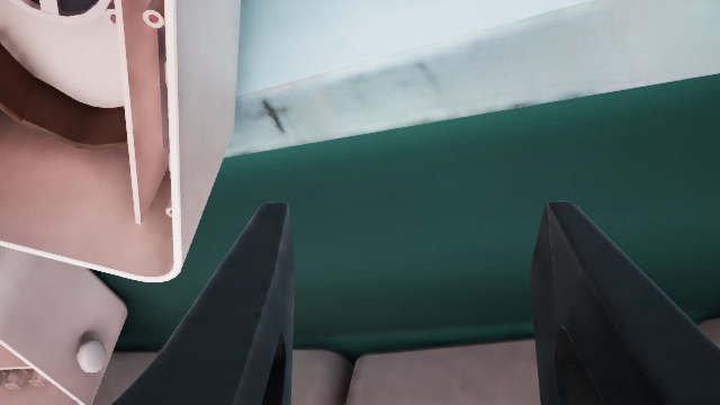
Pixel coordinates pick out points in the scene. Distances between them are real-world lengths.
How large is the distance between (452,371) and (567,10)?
0.706ft

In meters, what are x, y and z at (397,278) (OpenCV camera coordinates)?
(0.017, 0.034, 0.367)

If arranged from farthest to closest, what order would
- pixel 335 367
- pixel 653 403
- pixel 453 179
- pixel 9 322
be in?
pixel 335 367, pixel 9 322, pixel 453 179, pixel 653 403

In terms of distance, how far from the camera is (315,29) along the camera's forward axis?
0.235 metres

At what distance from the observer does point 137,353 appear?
46.5 cm

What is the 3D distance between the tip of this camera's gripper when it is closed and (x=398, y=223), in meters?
0.235

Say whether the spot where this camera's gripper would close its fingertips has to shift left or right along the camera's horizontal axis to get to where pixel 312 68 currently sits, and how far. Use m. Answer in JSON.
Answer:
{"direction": "left", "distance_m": 0.021}

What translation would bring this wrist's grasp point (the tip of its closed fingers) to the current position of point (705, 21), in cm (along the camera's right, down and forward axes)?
(8.4, -5.1, 11.2)

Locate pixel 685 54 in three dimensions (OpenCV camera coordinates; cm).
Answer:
(8.9, -4.0, 22.1)

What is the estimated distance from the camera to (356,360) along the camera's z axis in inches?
17.12

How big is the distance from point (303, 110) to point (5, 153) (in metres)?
0.096

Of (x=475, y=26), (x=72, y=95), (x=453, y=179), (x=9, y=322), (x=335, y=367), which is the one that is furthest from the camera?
(x=335, y=367)

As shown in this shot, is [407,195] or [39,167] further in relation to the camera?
[407,195]

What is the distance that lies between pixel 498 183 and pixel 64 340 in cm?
22.0

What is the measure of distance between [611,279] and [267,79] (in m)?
0.190

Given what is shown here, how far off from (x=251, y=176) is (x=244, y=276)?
0.255m

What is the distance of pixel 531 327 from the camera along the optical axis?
0.378 m

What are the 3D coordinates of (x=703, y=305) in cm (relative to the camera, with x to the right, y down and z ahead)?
(14.5, 4.3, 34.1)

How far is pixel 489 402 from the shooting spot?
1.202ft

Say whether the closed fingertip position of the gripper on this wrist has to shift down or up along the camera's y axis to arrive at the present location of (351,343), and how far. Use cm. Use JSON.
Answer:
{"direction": "down", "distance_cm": 7.0}

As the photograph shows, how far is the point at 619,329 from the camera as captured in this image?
0.070m

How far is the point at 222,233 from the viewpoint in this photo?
1.198 feet

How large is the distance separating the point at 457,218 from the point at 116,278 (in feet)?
0.620

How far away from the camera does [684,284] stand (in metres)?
0.332

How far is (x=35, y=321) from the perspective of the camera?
369 mm

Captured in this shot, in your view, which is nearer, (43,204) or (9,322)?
(43,204)

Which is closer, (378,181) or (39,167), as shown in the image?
(39,167)
